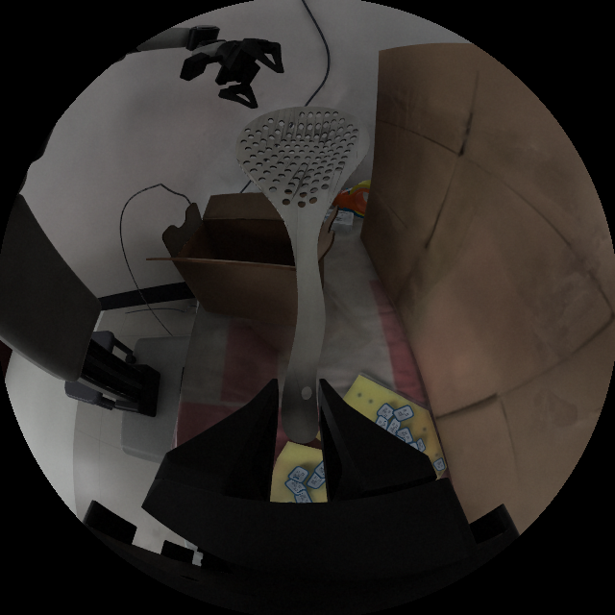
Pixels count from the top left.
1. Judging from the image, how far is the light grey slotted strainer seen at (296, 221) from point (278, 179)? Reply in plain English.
It comes to 5.1 centimeters.
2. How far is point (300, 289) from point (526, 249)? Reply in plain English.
Close to 18.7 centimeters.
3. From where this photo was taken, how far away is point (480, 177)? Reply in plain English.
Somewhere near 13.2 centimeters.
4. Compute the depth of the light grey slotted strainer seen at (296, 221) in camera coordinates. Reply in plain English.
13.6 centimeters from the camera.
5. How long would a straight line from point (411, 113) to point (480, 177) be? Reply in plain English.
That's roughly 14.5 centimeters.
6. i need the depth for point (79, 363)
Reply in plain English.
Looks like 20.0 centimeters.
